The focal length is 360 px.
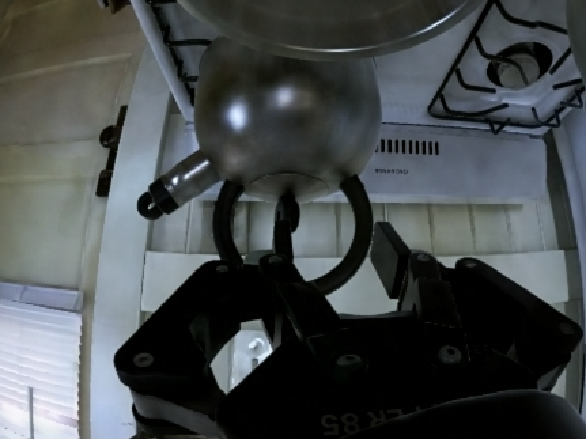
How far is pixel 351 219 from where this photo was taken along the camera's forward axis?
1.940ft

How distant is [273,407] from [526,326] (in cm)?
7.9

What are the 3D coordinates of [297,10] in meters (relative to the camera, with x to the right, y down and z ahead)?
(0.004, -0.137, 0.207)

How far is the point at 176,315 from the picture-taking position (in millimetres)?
93

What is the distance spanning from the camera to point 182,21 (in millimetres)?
331

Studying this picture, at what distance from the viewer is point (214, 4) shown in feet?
0.562

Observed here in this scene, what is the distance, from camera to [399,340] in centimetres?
9.2

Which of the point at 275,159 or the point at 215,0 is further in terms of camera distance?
the point at 275,159

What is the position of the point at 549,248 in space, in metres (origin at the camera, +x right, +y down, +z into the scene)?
(0.506, 0.063, 0.576)

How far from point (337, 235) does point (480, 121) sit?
295 mm

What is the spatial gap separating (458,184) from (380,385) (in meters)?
0.498

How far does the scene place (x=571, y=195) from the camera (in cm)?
52.3

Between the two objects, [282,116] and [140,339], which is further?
[282,116]

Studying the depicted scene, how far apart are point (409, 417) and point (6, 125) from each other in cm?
118.7

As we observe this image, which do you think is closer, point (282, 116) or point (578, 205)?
point (282, 116)

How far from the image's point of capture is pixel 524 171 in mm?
508

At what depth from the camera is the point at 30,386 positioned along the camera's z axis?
566 mm

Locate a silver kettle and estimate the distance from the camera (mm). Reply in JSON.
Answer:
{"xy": [280, 121], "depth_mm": 260}
